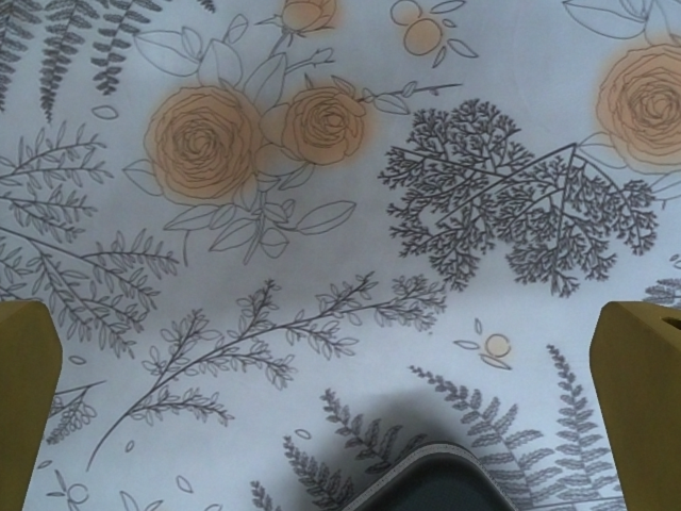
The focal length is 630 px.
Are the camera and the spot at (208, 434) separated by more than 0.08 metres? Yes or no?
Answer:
Yes.
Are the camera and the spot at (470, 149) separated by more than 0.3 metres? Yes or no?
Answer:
No.
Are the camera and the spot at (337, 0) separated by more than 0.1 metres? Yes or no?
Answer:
Yes.
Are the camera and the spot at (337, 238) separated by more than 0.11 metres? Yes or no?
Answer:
Yes.
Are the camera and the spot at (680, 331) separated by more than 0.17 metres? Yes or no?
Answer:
No.
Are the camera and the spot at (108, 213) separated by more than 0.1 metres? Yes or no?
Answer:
Yes.
